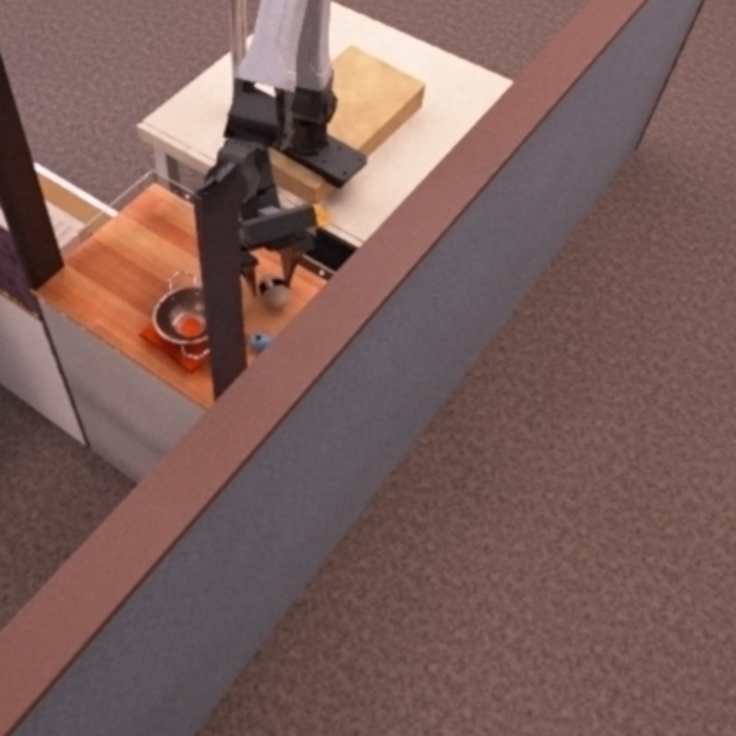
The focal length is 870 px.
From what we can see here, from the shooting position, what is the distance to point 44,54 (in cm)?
225.0

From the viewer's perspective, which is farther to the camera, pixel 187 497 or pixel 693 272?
pixel 693 272

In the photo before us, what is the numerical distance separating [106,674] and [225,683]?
55.1 centimetres

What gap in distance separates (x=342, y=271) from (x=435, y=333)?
0.362m

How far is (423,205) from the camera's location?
3.538 feet

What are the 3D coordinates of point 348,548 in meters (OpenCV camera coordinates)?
(-0.037, 0.322, 1.557)

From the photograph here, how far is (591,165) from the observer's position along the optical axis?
1771 mm

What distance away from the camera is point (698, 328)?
75.34 inches

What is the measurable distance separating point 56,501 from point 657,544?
1.094m

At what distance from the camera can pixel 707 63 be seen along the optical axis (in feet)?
7.995

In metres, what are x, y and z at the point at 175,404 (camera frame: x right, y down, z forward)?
(-0.271, 0.051, 1.195)

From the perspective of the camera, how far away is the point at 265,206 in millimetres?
1116

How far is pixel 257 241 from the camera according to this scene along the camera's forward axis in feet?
3.459

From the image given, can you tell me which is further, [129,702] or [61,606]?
[129,702]

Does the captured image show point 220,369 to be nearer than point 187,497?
No

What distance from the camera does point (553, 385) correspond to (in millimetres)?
1796

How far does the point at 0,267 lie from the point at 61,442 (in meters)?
0.481

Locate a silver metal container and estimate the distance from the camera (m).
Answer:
[167,314], 1.187 m
